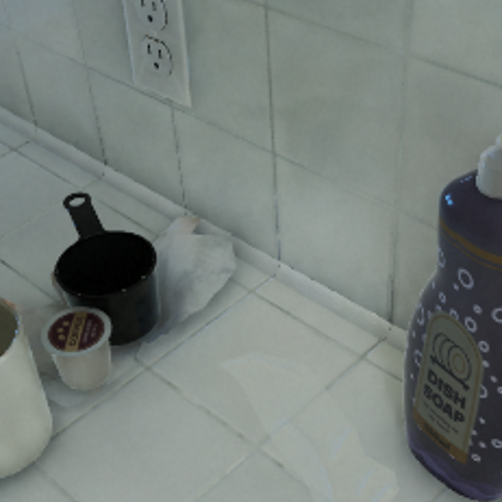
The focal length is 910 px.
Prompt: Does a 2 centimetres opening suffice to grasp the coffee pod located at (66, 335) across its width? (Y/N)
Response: N

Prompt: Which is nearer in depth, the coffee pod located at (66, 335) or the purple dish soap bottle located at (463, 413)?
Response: purple dish soap bottle

